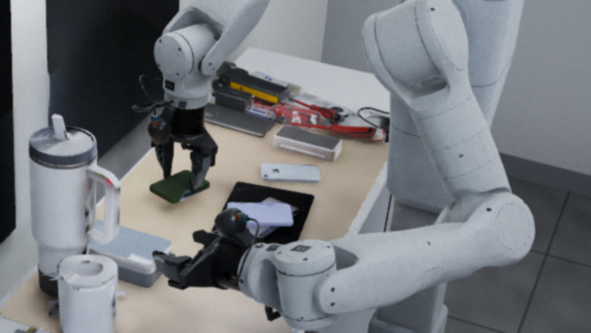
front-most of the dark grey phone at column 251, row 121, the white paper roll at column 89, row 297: the white paper roll
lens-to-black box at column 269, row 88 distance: 2.5 metres
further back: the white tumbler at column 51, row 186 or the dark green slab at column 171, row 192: the dark green slab
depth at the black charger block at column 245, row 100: 2.5 metres
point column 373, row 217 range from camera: 2.9 metres
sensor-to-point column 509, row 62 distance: 1.9 metres
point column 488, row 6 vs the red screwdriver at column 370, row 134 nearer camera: point column 488, row 6
